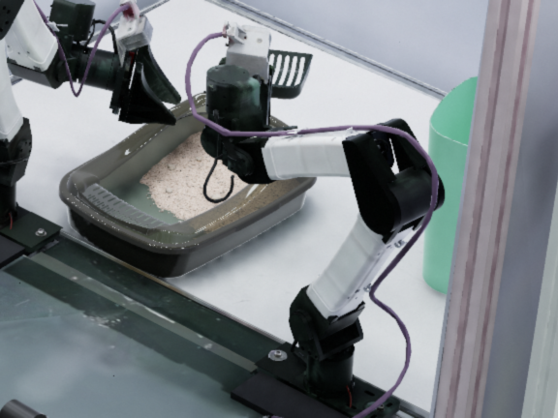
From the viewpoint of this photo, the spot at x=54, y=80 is 12.1 feet away.
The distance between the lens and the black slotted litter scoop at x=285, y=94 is 11.9 feet.
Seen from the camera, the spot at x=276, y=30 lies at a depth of 14.1 feet.
